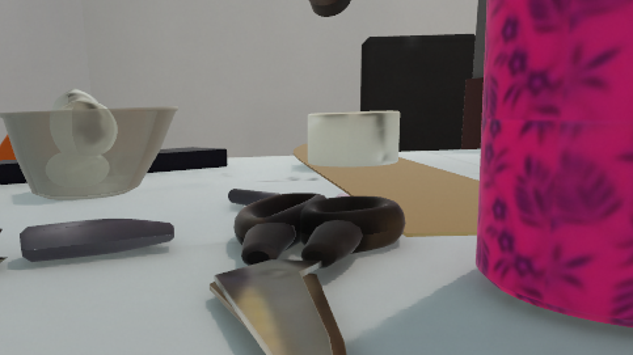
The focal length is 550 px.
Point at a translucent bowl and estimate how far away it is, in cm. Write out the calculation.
Location: (76, 163)
Endpoints: (15, 157), (159, 151)
Size in the image = √((159 - 15)² + (157 - 151)²) = 144 px
Actual size ≈ 10.0 cm
Distance = focal length · actual size / size in the image = 550 · 10.0 / 144 = 38.2 cm
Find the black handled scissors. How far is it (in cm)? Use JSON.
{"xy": [269, 284], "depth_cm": 17.0}
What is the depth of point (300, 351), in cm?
12.3
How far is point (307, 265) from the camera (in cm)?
18.9
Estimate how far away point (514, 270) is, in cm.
16.6
